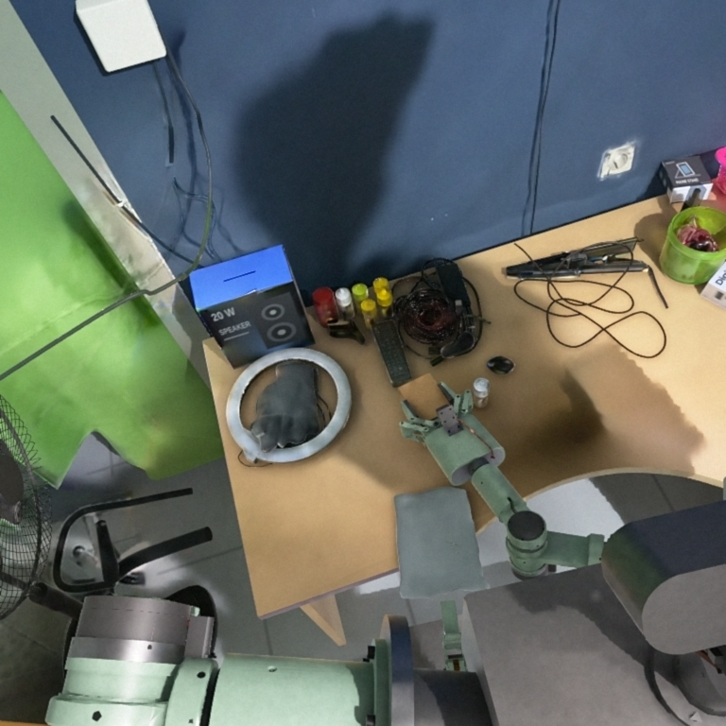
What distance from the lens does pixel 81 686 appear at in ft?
1.518

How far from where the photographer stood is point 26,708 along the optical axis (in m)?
1.757

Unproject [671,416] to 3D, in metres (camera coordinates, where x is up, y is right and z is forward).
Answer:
(-0.098, 0.568, 1.178)

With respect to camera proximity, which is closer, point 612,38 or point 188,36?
point 188,36

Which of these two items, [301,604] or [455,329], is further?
[455,329]

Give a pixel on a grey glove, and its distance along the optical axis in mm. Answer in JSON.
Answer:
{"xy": [294, 393], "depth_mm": 1267}

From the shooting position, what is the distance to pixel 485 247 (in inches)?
60.41

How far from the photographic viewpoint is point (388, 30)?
1.023 meters

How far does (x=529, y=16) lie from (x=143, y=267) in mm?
842

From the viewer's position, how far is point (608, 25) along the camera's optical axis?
1128mm

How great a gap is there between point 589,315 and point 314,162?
2.072 feet

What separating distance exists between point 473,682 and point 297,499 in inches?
28.34

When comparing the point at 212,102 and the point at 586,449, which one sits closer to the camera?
the point at 212,102

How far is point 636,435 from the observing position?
116.7 centimetres

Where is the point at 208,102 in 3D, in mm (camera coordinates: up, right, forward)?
(422, -250, 1037)

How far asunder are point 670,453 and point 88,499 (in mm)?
1727

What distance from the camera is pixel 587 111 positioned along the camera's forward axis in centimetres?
127.6

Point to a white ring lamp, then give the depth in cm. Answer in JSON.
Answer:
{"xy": [251, 371], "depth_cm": 130.9}

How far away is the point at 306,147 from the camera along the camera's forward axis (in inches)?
45.72

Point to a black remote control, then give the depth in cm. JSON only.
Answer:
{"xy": [387, 337], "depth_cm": 131.8}

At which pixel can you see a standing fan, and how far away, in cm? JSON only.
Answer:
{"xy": [51, 597], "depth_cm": 134.1}
